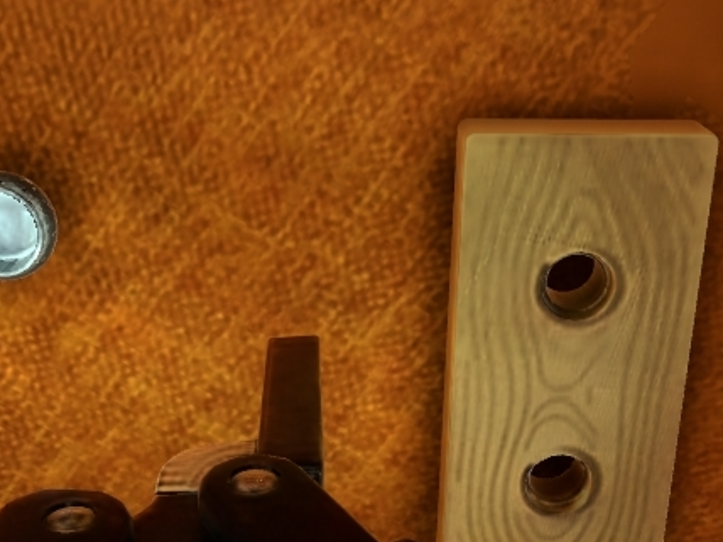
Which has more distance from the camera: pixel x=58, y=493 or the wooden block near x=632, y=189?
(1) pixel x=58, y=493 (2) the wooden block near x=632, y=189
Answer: (2)
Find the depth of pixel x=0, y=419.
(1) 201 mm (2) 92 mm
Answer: (1)
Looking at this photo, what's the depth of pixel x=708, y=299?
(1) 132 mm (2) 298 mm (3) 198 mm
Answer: (3)
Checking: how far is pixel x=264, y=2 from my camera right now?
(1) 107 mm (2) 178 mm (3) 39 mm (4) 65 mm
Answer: (2)
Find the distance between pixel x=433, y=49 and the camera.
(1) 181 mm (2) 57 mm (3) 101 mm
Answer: (1)
